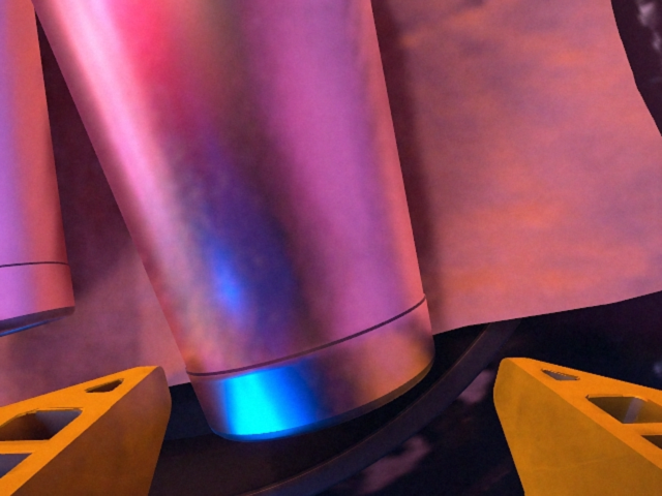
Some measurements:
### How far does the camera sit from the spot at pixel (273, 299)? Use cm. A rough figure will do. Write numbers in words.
seven centimetres

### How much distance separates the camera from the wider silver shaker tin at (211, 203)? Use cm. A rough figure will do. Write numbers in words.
seven centimetres

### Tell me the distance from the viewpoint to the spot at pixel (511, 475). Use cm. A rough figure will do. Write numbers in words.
thirteen centimetres

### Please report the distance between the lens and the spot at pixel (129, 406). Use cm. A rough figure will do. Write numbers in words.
eight centimetres

